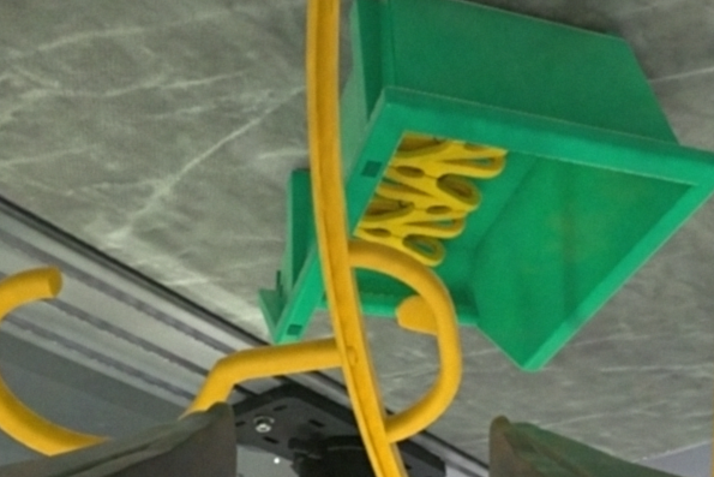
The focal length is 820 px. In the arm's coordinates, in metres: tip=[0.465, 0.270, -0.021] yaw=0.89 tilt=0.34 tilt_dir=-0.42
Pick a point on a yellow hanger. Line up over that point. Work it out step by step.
Yellow hanger: at (321, 352)
Spot straight below the gripper: (338, 24)
Offset right in the image ≈ -0.010 m
Offset up in the image ≈ -0.070 m
Image right, in the arm's axes = (cos(yaw), sin(yaw)) = (cos(0.89), sin(0.89)) = (0.629, 0.777)
Image up, in the arm's axes = (-sin(yaw), cos(yaw)) = (-0.777, 0.629)
Move = offset right × image right + offset up × image up = -0.010 × (0.629, 0.777) + (-0.070) × (-0.777, 0.629) = (0.048, -0.052) m
Target = tip + move = (0.465, 0.270) + (0.048, -0.052) = (0.513, 0.218) m
Distance to move = √(0.048² + (-0.052)²) = 0.071 m
Lined up already (within 0.02 m)? 0.071 ≥ 0.02, so no
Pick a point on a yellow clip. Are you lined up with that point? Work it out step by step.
Yellow clip: at (431, 180)
Spot straight below the gripper: (338, 24)
Offset right in the image ≈ 0.032 m
Offset up in the image ≈ -0.178 m
Image right, in the arm's axes = (cos(yaw), sin(yaw)) = (cos(0.89), sin(0.89)) = (0.629, 0.777)
Image up, in the arm's axes = (-sin(yaw), cos(yaw)) = (-0.777, 0.629)
Move = offset right × image right + offset up × image up = 0.032 × (0.629, 0.777) + (-0.178) × (-0.777, 0.629) = (0.158, -0.087) m
Target = tip + move = (0.465, 0.270) + (0.158, -0.087) = (0.623, 0.183) m
Distance to move = √(0.158² + (-0.087)²) = 0.180 m
Lined up (within 0.02 m)? 0.180 ≥ 0.02, so no
